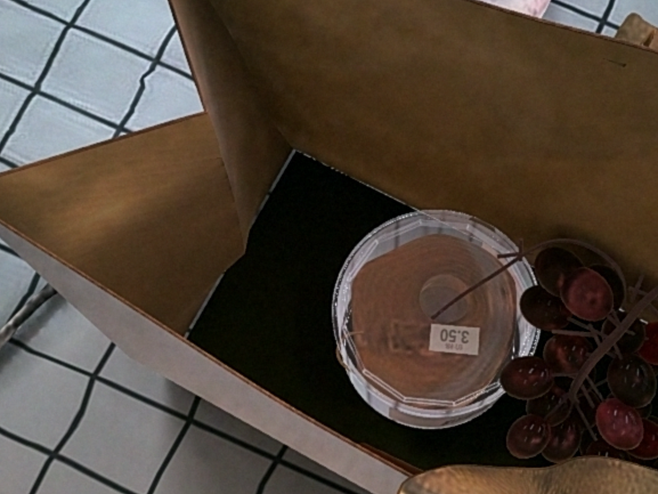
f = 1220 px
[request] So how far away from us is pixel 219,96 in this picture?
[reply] Estimated at 398 millimetres.
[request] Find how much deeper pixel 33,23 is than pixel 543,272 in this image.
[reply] That's about 148 millimetres.
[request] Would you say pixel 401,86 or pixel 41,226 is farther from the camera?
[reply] Pixel 401,86 is further away.
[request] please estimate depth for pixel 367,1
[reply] It's 355 millimetres away.
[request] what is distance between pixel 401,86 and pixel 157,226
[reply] Looks like 96 millimetres.
